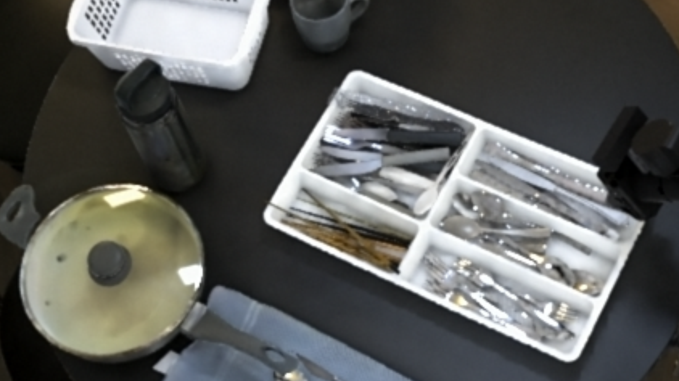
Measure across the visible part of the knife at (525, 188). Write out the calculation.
Real size ≈ 22.5 cm
Edge pixels: (474, 161), (607, 232)
Size in pixels = √((607 − 474)² + (232 − 161)²) = 151 px
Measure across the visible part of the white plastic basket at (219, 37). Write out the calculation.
Real size ≈ 30.4 cm
Edge pixels: (74, 1), (265, 30)
Size in pixels = √((265 − 74)² + (30 − 1)²) = 193 px
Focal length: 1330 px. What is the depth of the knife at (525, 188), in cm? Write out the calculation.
Depth = focal length × real size ÷ size in pixels = 1330 × 22.5 ÷ 151 = 198.2 cm
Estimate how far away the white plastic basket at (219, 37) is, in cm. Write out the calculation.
Depth = focal length × real size ÷ size in pixels = 1330 × 30.4 ÷ 193 = 209.5 cm
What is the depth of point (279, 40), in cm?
214.7
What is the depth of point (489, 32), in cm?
210.2
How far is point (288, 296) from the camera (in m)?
1.945
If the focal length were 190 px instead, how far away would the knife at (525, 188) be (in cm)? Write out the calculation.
Depth = focal length × real size ÷ size in pixels = 190 × 22.5 ÷ 151 = 28.3 cm
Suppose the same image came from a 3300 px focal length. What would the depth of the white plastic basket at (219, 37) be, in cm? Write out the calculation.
Depth = focal length × real size ÷ size in pixels = 3300 × 30.4 ÷ 193 = 519.8 cm
